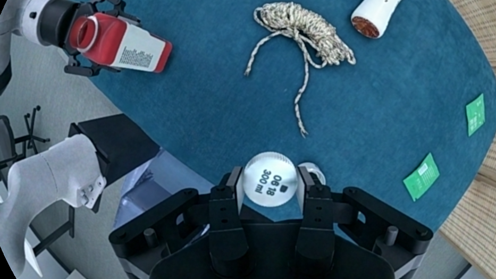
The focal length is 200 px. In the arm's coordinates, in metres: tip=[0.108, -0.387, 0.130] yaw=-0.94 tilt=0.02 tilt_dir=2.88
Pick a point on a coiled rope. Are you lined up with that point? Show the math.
Coiled rope: pixel (332, 45)
Going straight down, the gripper lands at: (271, 129)
Offset right in the picture ≈ 0.100 m
Offset up in the picture ≈ 0.144 m
Picture right, in the arm's axes = (cos(yaw), sin(yaw)) = (cos(-0.94), sin(-0.94)) = (0.590, -0.808)
Picture up, in the arm's axes = (-sin(yaw), cos(yaw)) = (0.808, 0.590)
Move = offset right × picture right + offset up × picture up = 0.100 × (0.590, -0.808) + 0.144 × (0.808, 0.590) = (0.175, 0.004) m
Target = tip + move = (0.108, -0.387) + (0.175, 0.004) = (0.283, -0.383) m
Distance to move = √(0.175² + 0.004²) = 0.175 m
Lined up (within 0.02 m)? 0.175 ≥ 0.02, so no
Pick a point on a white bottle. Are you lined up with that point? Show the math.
White bottle: pixel (377, 6)
Going straight down, the gripper lands at: (271, 129)
Offset right in the picture ≈ 0.179 m
Offset up in the picture ≈ 0.218 m
Picture right, in the arm's axes = (cos(yaw), sin(yaw)) = (cos(-0.94), sin(-0.94)) = (0.590, -0.808)
Picture up, in the arm's axes = (-sin(yaw), cos(yaw)) = (0.808, 0.590)
Move = offset right × picture right + offset up × picture up = 0.179 × (0.590, -0.808) + 0.218 × (0.808, 0.590) = (0.282, -0.016) m
Target = tip + move = (0.108, -0.387) + (0.282, -0.016) = (0.390, -0.403) m
Distance to move = √(0.282² + (-0.016)²) = 0.282 m
Lined up (within 0.02 m)? 0.282 ≥ 0.02, so no
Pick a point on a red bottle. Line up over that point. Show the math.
Red bottle: pixel (96, 43)
Going straight down, the gripper lands at: (271, 129)
Offset right in the picture ≈ -0.191 m
Offset up in the picture ≈ 0.132 m
Picture right, in the arm's axes = (cos(yaw), sin(yaw)) = (cos(-0.94), sin(-0.94)) = (0.590, -0.808)
Picture up, in the arm's axes = (-sin(yaw), cos(yaw)) = (0.808, 0.590)
Move = offset right × picture right + offset up × picture up = -0.191 × (0.590, -0.808) + 0.132 × (0.808, 0.590) = (-0.006, 0.232) m
Target = tip + move = (0.108, -0.387) + (-0.006, 0.232) = (0.102, -0.155) m
Distance to move = √((-0.006)² + 0.232²) = 0.232 m
Lined up before the move (within 0.02 m)? 0.232 ≥ 0.02, so no
